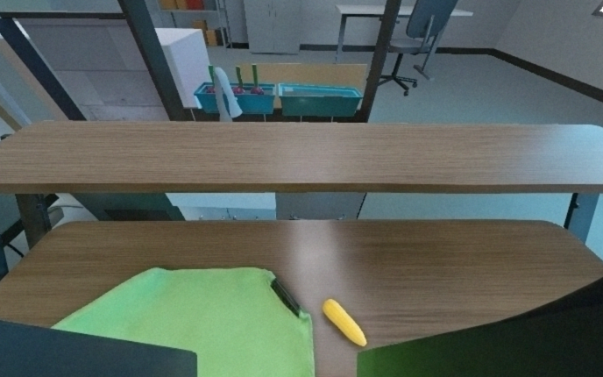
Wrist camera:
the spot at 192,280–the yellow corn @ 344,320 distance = 18.7 cm
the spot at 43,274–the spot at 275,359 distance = 31.3 cm
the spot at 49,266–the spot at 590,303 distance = 43.8 cm
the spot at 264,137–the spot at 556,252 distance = 43.7 cm
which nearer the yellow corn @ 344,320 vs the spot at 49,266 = The yellow corn @ 344,320
